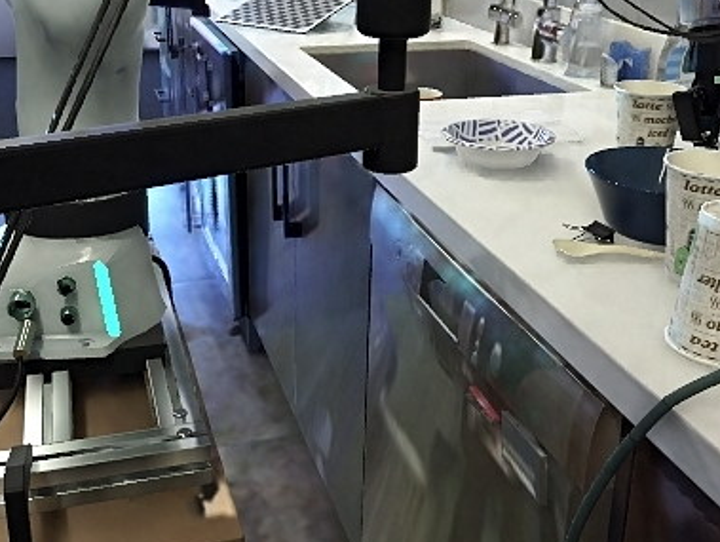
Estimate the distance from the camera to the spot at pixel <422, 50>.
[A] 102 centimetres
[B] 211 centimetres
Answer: B
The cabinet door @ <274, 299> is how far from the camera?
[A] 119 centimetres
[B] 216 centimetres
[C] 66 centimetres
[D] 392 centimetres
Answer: B
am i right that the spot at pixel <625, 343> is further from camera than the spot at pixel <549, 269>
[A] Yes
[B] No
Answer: B
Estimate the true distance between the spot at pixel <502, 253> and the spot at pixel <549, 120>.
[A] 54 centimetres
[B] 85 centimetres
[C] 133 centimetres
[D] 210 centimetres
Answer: A
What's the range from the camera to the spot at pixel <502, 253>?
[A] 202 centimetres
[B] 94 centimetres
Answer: B
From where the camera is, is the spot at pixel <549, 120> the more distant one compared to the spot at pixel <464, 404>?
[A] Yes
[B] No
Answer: A
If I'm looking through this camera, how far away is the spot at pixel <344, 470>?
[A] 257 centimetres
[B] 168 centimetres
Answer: B
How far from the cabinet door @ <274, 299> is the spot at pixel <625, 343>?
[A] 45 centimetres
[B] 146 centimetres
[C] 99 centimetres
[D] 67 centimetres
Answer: B
